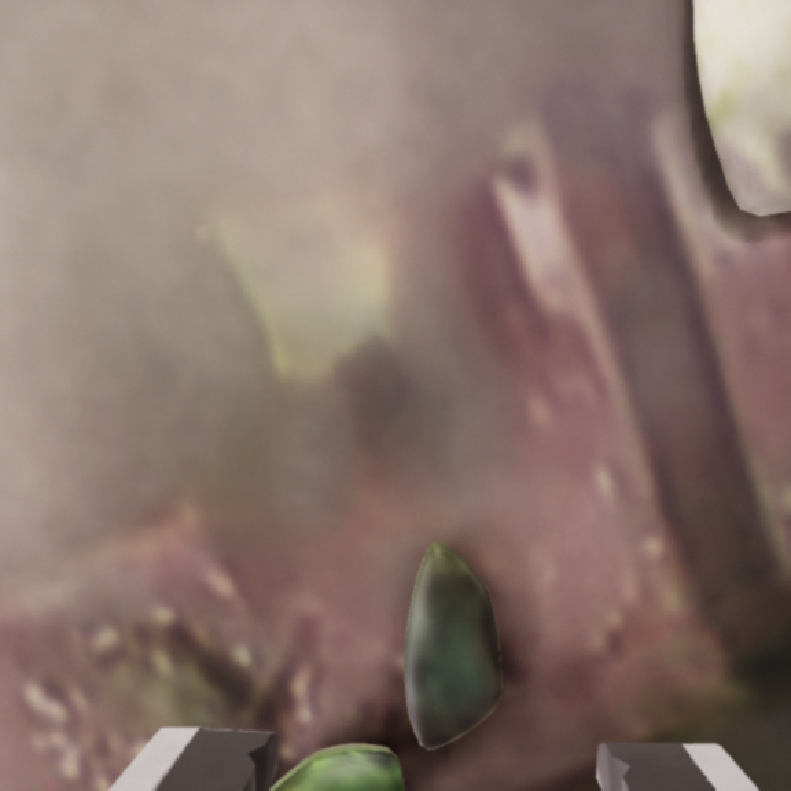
fingers to the pepper scrap at pixel (446,647) forward along the gripper's pointing direction - 6.1 cm.
the pepper scrap at pixel (446,647) horizontal offset from tool tip - Right: 0.3 cm.
alignment offset from the gripper's centerline to the spot at (437,580) - Right: 0.1 cm, up: 1.1 cm.
